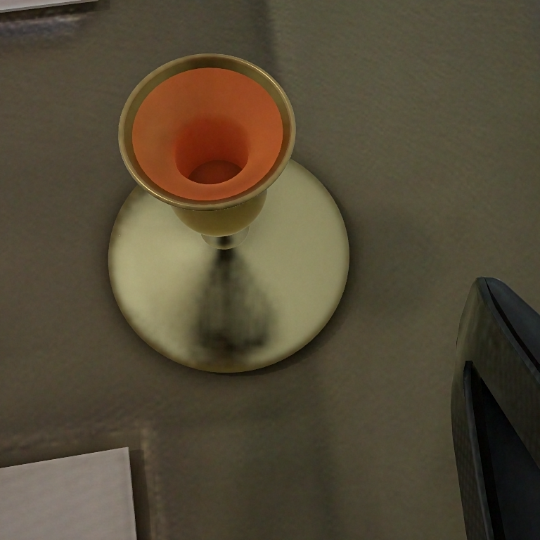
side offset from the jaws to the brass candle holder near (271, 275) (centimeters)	right 1.2
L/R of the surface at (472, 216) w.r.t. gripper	right
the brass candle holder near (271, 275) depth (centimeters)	17.7
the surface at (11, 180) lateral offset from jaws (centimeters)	left 7.0
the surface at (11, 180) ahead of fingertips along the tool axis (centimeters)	10.0
